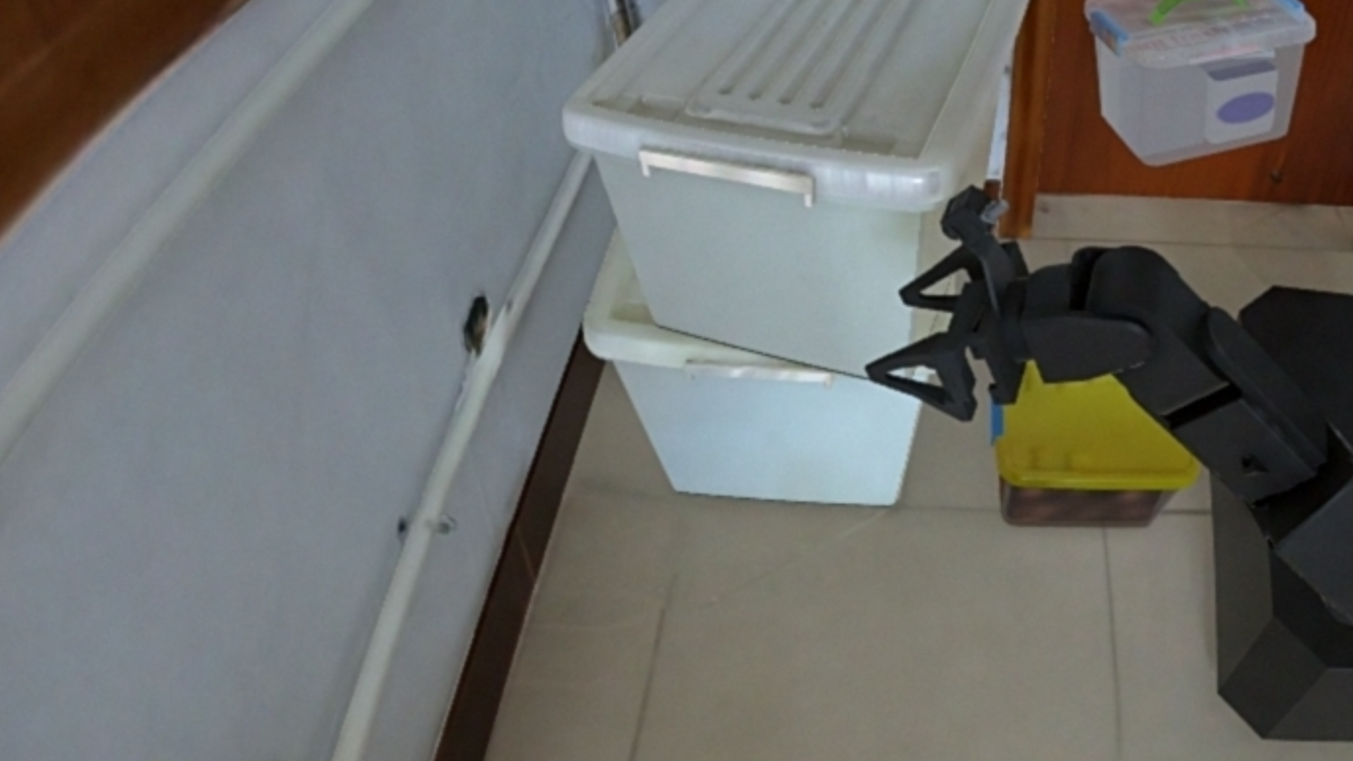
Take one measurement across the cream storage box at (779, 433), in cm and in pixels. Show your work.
True size: about 35.2 cm
Edge pixels: (643, 425), (912, 442)
Size in the image = sqrt((912 - 643)^2 + (442 - 425)^2) = 270 px
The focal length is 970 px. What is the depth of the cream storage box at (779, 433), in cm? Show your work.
Distance from the camera = focal length * true size / size in the image = 970 * 35.2 / 270 = 126.5 cm
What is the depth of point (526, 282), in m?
1.170
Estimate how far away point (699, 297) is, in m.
1.032
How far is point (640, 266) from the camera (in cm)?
103.7
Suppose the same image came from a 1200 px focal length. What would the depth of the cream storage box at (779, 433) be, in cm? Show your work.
Distance from the camera = focal length * true size / size in the image = 1200 * 35.2 / 270 = 156.4 cm
